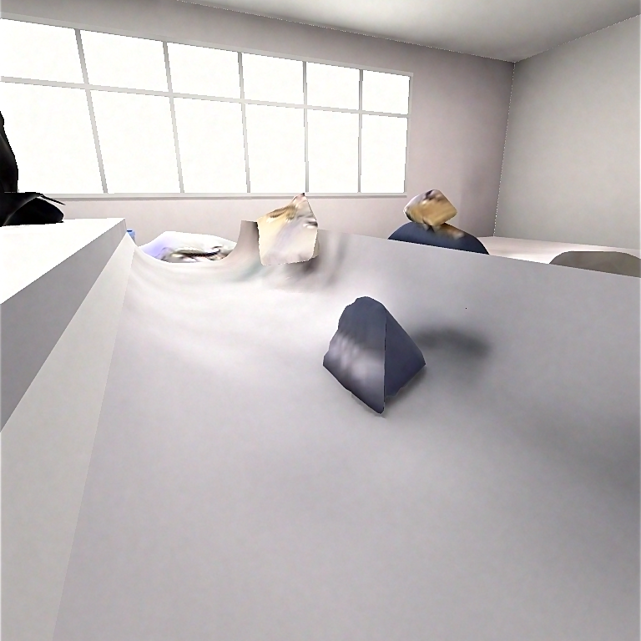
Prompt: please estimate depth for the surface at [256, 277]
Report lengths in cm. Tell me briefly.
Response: 95.1 cm or so.

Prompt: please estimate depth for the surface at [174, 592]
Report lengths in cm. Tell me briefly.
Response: 14.6 cm or so.

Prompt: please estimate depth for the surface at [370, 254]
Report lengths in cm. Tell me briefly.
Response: 61.6 cm or so.

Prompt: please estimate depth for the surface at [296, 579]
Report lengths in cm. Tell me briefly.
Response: 18.0 cm or so.

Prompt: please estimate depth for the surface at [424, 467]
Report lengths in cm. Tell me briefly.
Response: 27.3 cm or so.

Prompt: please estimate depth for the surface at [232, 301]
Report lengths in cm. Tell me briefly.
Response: 73.9 cm or so.

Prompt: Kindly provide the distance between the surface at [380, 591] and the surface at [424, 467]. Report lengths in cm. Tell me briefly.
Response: My estimate is 10.5 cm.

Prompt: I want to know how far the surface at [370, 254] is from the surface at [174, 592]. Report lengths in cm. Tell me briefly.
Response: Just about 53.5 cm.

